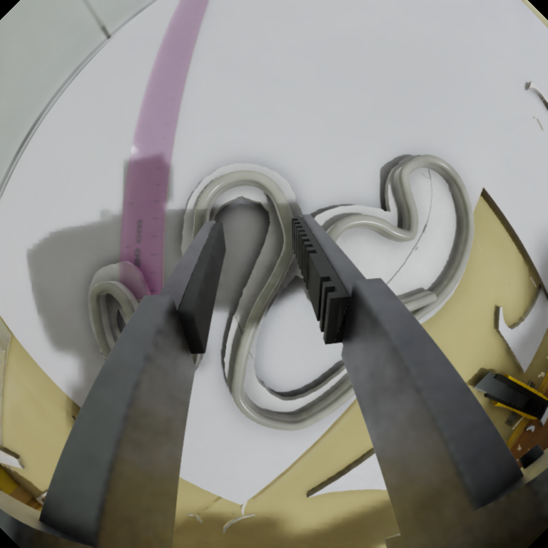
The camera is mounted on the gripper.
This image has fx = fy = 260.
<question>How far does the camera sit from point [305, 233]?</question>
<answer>About 3.0 in</answer>
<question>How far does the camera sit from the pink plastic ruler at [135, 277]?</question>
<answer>About 5.1 in</answer>
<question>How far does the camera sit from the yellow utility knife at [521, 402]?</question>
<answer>About 5.8 in</answer>
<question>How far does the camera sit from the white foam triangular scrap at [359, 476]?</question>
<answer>About 5.8 in</answer>
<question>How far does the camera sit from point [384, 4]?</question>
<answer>About 5.4 in</answer>
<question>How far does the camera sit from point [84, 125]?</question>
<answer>About 5.1 in</answer>
